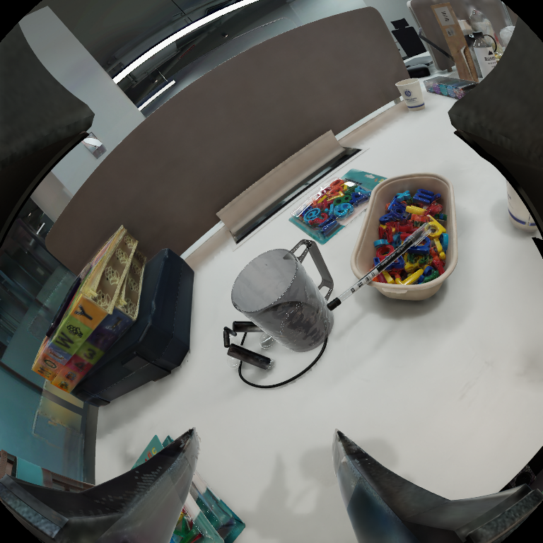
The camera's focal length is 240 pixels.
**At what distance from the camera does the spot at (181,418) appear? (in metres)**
0.293

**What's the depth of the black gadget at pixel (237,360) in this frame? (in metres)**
0.291

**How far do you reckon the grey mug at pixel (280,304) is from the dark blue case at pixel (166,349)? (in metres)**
0.240

